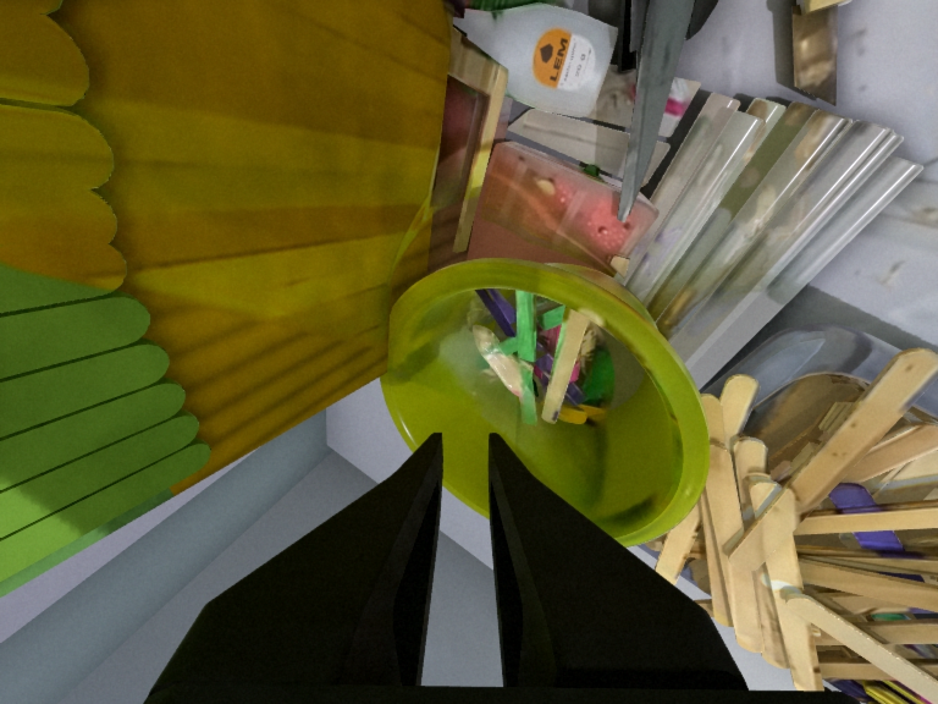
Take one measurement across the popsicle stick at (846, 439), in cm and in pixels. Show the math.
Real size ≈ 9.3 cm
Edge pixels: (730, 563), (931, 350)
Size in the image = sqrt((931 - 730)^2 + (563 - 350)^2) = 293 px
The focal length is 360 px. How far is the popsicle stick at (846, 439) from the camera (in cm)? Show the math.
Distance = focal length * real size / size in the image = 360 * 9.3 / 293 = 11.4 cm
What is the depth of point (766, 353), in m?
0.120
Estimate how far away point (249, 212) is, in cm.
7.7
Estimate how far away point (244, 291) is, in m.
0.084
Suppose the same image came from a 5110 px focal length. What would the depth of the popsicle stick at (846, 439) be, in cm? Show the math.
Distance = focal length * real size / size in the image = 5110 * 9.3 / 293 = 162.2 cm
